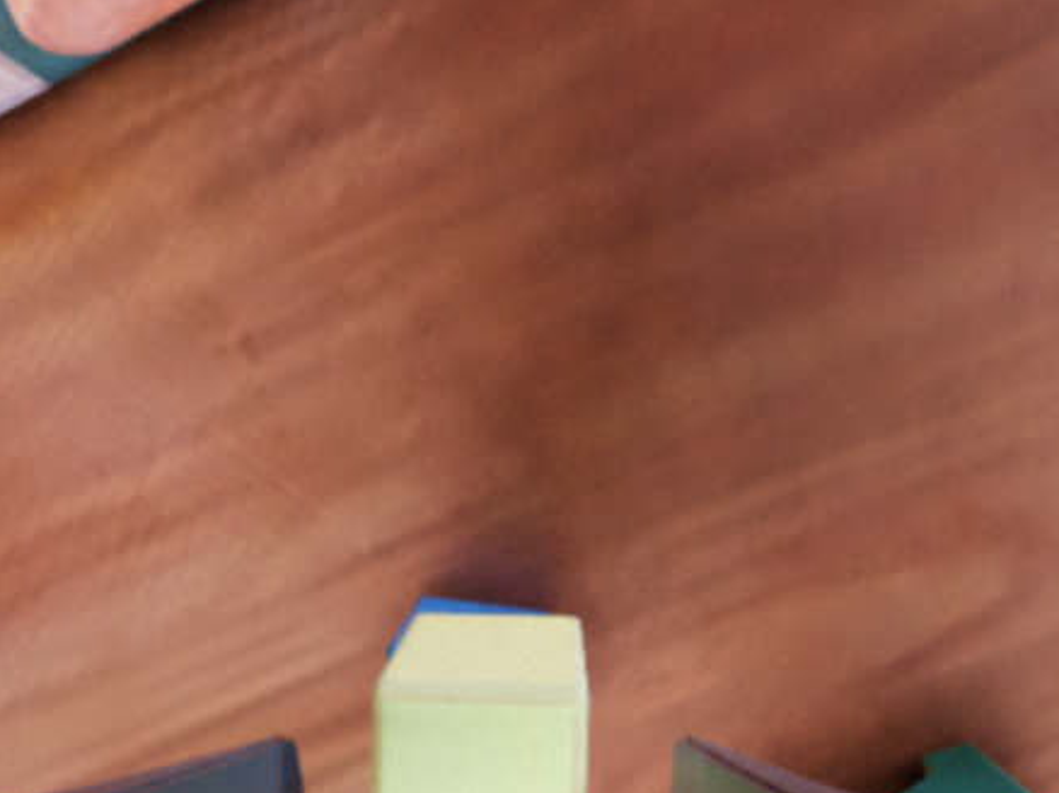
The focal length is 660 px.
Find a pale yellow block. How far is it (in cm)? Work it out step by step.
Position in the image: (450, 724)
Edges: (370, 763), (587, 768)
Size in pixels = √((587 - 370)² + (768 - 763)²) = 217 px
True size ≈ 2.8 cm
Depth = focal length × true size / size in pixels = 660 × 2.8 / 217 = 8.5 cm
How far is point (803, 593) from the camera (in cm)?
14.4
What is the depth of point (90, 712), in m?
0.147
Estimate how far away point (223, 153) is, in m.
0.145
